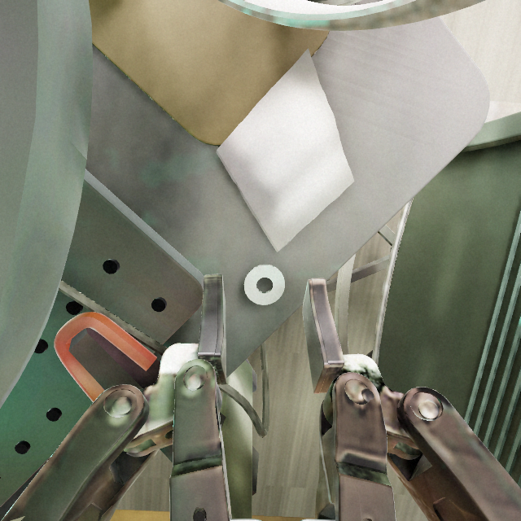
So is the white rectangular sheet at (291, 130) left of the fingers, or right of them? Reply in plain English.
The white rectangular sheet at (291, 130) is positioned to the gripper's right.

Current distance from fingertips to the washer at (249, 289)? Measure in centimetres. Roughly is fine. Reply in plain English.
The Euclidean distance from the gripper fingertips to the washer at (249, 289) is 2 cm.

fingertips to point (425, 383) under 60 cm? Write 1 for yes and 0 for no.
1

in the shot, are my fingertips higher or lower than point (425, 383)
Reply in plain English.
The fingertips are higher in the shot.

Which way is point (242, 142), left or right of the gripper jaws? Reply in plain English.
The side of the gripper that point (242, 142) is on is the left.

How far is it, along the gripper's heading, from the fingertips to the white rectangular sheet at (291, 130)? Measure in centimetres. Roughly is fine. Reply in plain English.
The gripper's remaining advance to be level with the white rectangular sheet at (291, 130) is 5 cm.

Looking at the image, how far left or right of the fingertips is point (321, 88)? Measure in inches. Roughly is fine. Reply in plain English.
The lateral move that lines the hand up with point (321, 88) is 1 in right.

